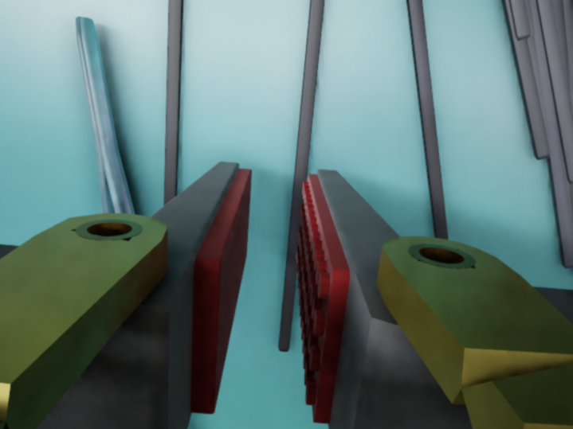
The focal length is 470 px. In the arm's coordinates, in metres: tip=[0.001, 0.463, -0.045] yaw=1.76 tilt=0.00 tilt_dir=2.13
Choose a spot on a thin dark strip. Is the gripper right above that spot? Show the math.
Thin dark strip: at (287, 320)
Where the gripper would land: (275, 193)
Offset right in the picture ≈ 0.006 m
Offset up in the picture ≈ -0.037 m
Picture right, in the arm's axes = (cos(yaw), sin(yaw)) = (cos(1.76), sin(1.76)) = (-0.188, 0.982)
Picture up, in the arm's axes = (-sin(yaw), cos(yaw)) = (-0.982, -0.188)
Move = offset right × picture right + offset up × picture up = 0.006 × (-0.188, 0.982) + (-0.037) × (-0.982, -0.188) = (0.035, 0.013) m
Goal = tip + move = (0.001, 0.463) + (0.035, 0.013) = (0.036, 0.476) m
Distance to move = √(0.035² + 0.013²) = 0.037 m
Lined up (within 0.02 m)? 0.037 ≥ 0.02, so no
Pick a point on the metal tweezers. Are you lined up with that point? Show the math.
Metal tweezers: at (100, 118)
Where the gripper would land: (275, 193)
Offset right in the picture ≈ -0.044 m
Offset up in the picture ≈ 0.018 m
Picture right, in the arm's axes = (cos(yaw), sin(yaw)) = (cos(1.76), sin(1.76)) = (-0.188, 0.982)
Picture up, in the arm's axes = (-sin(yaw), cos(yaw)) = (-0.982, -0.188)
Move = offset right × picture right + offset up × picture up = -0.044 × (-0.188, 0.982) + 0.018 × (-0.982, -0.188) = (-0.009, -0.047) m
Goal = tip + move = (0.001, 0.463) + (-0.009, -0.047) = (-0.008, 0.416) m
Distance to move = √((-0.009)² + (-0.047)²) = 0.048 m
Lined up (within 0.02 m)? 0.048 ≥ 0.02, so no
